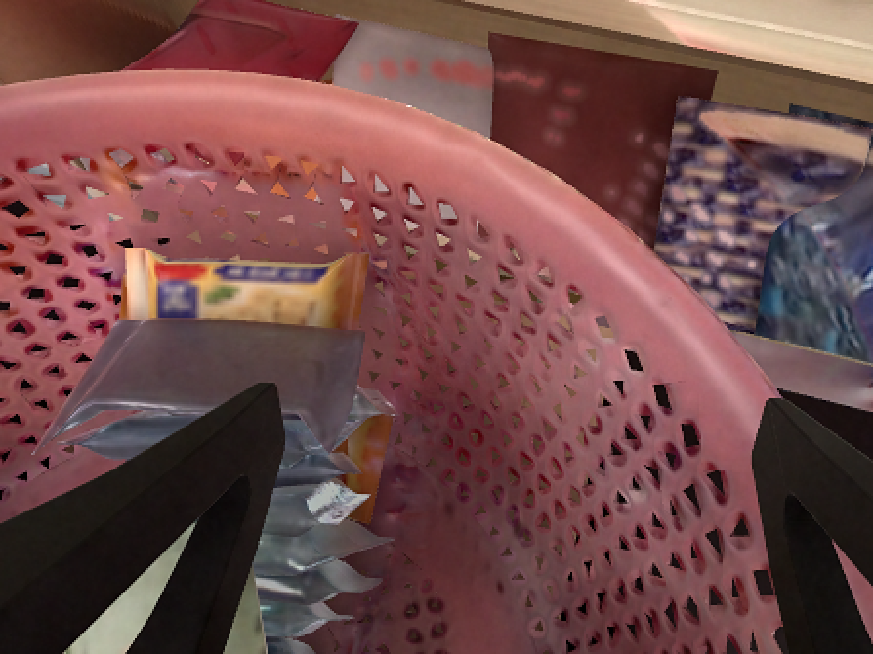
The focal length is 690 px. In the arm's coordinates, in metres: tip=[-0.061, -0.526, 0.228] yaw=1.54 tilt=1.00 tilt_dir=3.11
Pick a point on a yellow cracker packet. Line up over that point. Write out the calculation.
Yellow cracker packet: at (299, 289)
Where the gripper would land: (505, 527)
Error right in the image: about -0.077 m
Error up in the image: about 0.068 m
Image right, in the arm's axes = (cos(yaw), sin(yaw)) = (cos(1.54), sin(1.54)) = (0.031, 1.000)
Image up, in the arm's axes = (-sin(yaw), cos(yaw)) = (-1.000, 0.031)
Move = error right * image right + error up * image up = -0.077 * (0.031, 1.000) + 0.068 * (-1.000, 0.031) = (-0.070, -0.075) m
Goal = tip + move = (-0.061, -0.526) + (-0.070, -0.075) = (-0.131, -0.601) m
Length of the move = sqrt((-0.070)^2 + (-0.075)^2) = 0.103 m
Lined up already (within 0.02 m)? 0.103 >= 0.02, so no
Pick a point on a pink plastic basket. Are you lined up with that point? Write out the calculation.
Pink plastic basket: at (524, 196)
Where the gripper would land: (505, 527)
Error right in the image: about -0.001 m
Error up in the image: about 0.082 m
Image right, in the arm's axes = (cos(yaw), sin(yaw)) = (cos(1.54), sin(1.54)) = (0.031, 1.000)
Image up, in the arm's axes = (-sin(yaw), cos(yaw)) = (-1.000, 0.031)
Move = error right * image right + error up * image up = -0.001 * (0.031, 1.000) + 0.082 * (-1.000, 0.031) = (-0.082, 0.002) m
Goal = tip + move = (-0.061, -0.526) + (-0.082, 0.002) = (-0.143, -0.524) m
Length of the move = sqrt((-0.082)^2 + 0.002^2) = 0.082 m
Lined up (within 0.02 m)? 0.082 >= 0.02, so no
